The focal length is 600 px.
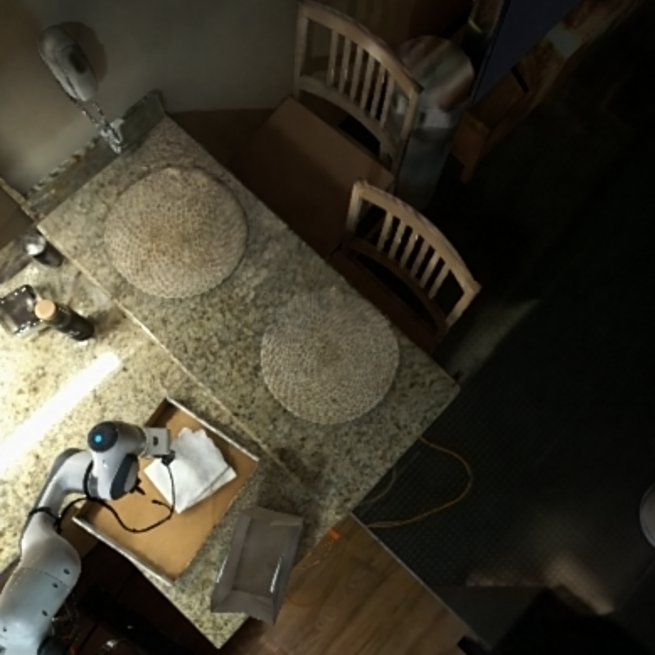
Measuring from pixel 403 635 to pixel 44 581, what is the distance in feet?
5.433

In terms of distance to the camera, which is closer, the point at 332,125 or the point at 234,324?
the point at 234,324

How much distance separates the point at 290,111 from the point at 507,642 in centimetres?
225.0

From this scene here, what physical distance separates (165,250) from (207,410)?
0.465 meters

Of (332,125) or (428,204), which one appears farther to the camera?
(428,204)

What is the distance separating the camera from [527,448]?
8.409ft

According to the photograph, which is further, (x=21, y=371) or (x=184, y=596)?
(x=21, y=371)

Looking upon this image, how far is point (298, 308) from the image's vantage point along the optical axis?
5.636 feet

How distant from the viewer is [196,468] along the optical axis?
5.556ft

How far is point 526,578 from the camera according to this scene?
2422 millimetres

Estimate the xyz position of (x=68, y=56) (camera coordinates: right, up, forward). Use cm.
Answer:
(-54.5, 57.2, 140.0)

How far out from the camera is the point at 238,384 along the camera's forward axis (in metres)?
1.668

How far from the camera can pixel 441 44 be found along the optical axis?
2.124 meters

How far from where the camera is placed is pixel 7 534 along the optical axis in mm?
1687

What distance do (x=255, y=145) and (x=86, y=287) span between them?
76.2 centimetres

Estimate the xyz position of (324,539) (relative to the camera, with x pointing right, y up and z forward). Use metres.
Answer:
(-0.011, -0.891, 2.477)

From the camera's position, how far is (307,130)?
7.249 ft
